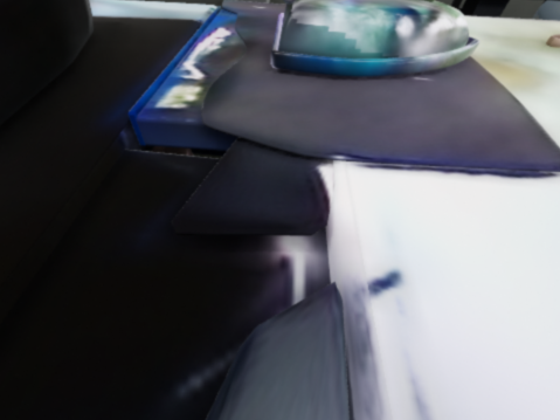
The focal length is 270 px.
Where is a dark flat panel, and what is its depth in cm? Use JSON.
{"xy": [247, 186], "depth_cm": 17.3}
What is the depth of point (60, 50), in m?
0.26
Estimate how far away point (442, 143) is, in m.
0.20
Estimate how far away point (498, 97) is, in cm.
24.3
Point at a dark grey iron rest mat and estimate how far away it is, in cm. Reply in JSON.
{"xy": [389, 119], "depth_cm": 21.7}
